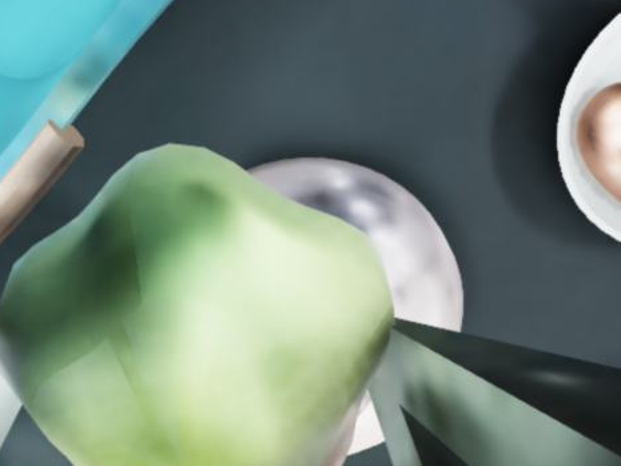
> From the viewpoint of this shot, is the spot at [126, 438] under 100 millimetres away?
yes
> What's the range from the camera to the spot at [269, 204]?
The depth at the spot at [269, 204] is 87 millimetres.
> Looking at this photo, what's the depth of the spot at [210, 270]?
By my estimate, the spot at [210, 270] is 74 millimetres from the camera.
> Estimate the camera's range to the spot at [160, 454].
Relative to the camera, the spot at [160, 454] sits at a depth of 71 millimetres.
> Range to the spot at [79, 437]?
The spot at [79, 437] has a depth from the camera of 73 millimetres.
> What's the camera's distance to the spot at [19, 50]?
Measured from the camera, the spot at [19, 50] is 254 millimetres away.
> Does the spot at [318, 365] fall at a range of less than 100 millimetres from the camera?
yes
